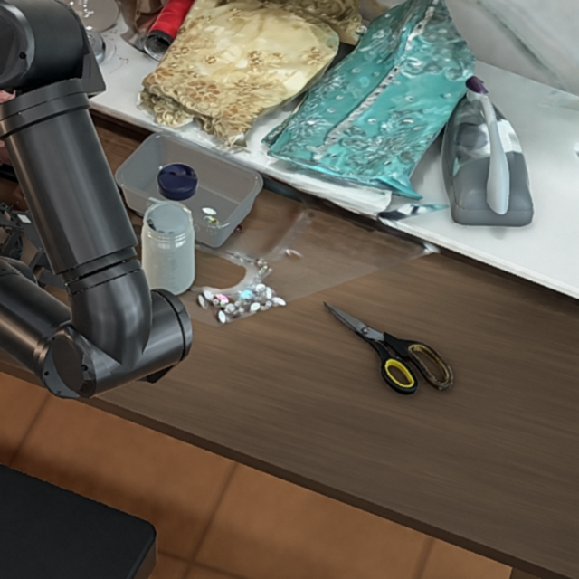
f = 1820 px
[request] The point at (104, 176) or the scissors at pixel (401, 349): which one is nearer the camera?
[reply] The point at (104, 176)
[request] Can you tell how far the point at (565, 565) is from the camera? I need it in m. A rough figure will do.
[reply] Around 2.0 meters
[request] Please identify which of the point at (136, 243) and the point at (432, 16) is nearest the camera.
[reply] The point at (136, 243)
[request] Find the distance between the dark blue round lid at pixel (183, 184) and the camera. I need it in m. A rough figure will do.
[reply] Around 2.4 meters
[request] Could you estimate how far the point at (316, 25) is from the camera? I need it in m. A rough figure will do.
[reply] Around 2.5 meters
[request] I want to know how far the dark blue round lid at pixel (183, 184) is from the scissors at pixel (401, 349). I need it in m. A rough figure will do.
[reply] Around 0.4 meters
